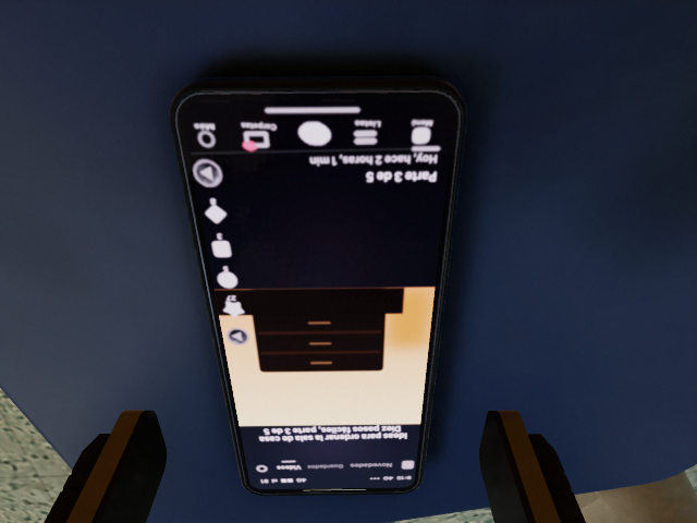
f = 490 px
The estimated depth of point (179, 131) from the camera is 13 centimeters.
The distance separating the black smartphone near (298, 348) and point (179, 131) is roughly 8 centimeters.
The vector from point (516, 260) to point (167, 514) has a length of 20 centimeters.
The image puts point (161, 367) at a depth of 18 centimeters.
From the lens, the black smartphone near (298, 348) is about 16 centimeters away.
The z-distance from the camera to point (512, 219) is 15 centimeters.
